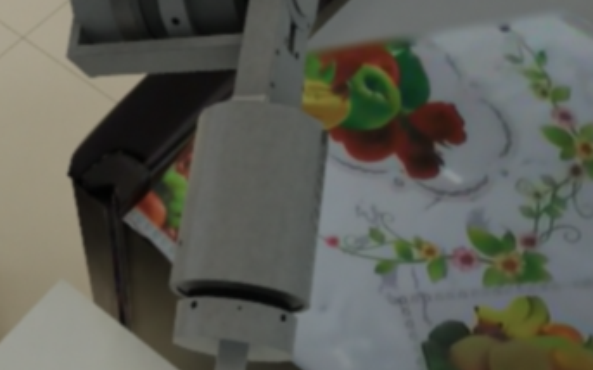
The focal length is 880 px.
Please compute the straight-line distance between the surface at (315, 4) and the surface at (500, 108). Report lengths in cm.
49.9 cm

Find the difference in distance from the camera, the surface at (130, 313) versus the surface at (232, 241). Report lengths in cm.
64.1 cm

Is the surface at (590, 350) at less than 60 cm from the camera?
no

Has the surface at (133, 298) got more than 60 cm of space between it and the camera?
yes

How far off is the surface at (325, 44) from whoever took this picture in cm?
98.8 cm

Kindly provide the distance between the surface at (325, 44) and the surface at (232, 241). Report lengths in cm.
60.2 cm

